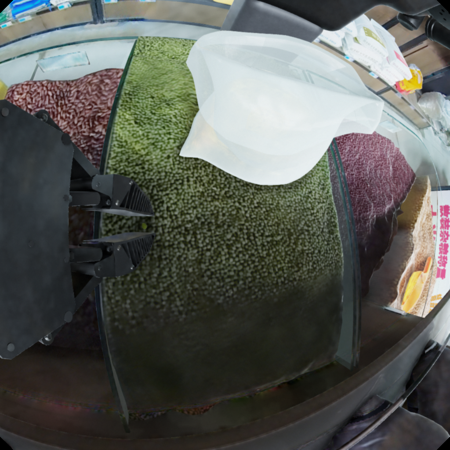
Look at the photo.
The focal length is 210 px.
the point at [268, 267] side-to-side offset from the jaws: 11.4 cm right
the point at [294, 206] side-to-side offset from the jaws: 15.0 cm right
the point at [259, 5] side-to-side offset from the jaws: 12.6 cm right
the point at [259, 5] forward distance from tips along the approach axis: 7.5 cm
